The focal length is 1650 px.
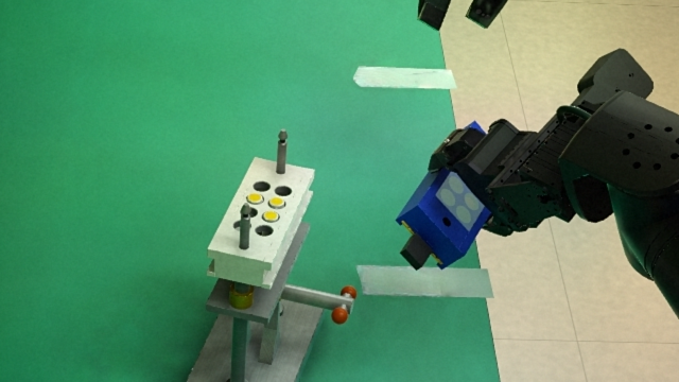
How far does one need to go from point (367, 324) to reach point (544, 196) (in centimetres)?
43.9

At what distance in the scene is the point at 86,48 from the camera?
2084mm

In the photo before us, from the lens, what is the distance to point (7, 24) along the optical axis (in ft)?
6.94

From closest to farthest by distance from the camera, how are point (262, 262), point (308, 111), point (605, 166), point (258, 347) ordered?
point (605, 166), point (262, 262), point (258, 347), point (308, 111)

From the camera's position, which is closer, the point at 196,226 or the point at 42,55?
the point at 196,226

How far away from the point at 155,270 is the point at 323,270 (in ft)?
0.58

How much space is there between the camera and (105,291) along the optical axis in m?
1.72

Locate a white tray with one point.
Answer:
[234,264]

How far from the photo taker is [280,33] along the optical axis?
2.15 m

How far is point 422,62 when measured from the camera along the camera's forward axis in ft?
6.94

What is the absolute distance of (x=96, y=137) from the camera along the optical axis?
1.93 meters

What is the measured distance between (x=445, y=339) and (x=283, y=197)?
0.26 meters

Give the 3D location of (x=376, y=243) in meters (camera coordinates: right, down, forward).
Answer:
(0.040, 0.058, 1.814)

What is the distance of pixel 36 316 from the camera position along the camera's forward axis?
168.0 cm

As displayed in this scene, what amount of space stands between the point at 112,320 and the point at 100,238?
135 mm

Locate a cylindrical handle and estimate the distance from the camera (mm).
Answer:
(312,296), 1573 mm

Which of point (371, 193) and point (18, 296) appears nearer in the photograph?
point (18, 296)

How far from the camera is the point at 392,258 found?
1796 mm

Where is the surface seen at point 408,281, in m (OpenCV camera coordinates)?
(0.074, 0.097, 1.766)
